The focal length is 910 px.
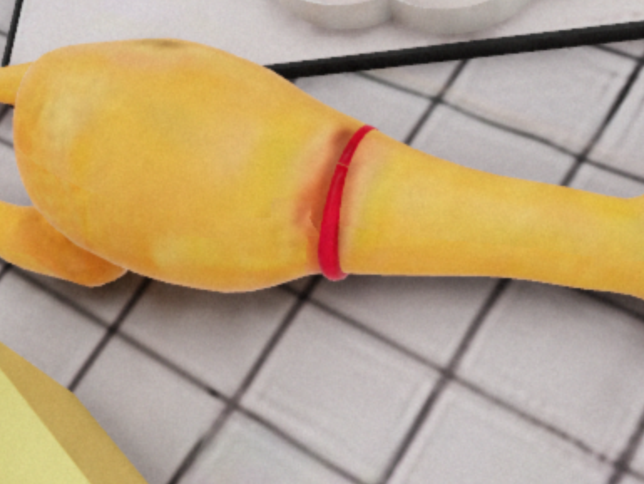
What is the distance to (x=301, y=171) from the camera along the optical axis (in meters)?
0.241

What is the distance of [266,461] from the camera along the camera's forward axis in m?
0.257

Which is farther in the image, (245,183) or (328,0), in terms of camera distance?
(328,0)

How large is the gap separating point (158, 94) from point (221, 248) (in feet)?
0.146

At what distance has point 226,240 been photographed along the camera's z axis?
0.788 feet

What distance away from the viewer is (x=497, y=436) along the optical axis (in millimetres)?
249

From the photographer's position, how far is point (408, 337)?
0.265m

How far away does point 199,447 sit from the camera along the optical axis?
26.2 centimetres

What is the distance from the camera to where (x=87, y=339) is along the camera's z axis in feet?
0.934

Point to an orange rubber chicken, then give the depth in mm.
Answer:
(183, 138), 237 mm

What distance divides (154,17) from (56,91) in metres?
0.096

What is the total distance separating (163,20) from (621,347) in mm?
193

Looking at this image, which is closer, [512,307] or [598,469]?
[598,469]

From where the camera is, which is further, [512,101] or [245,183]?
[512,101]

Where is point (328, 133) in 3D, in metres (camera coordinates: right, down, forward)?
(0.002, -0.029, 0.247)

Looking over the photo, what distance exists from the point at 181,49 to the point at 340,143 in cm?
5.3

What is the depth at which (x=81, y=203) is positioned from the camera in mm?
247

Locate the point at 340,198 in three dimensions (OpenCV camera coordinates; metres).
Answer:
(0.005, -0.011, 0.242)
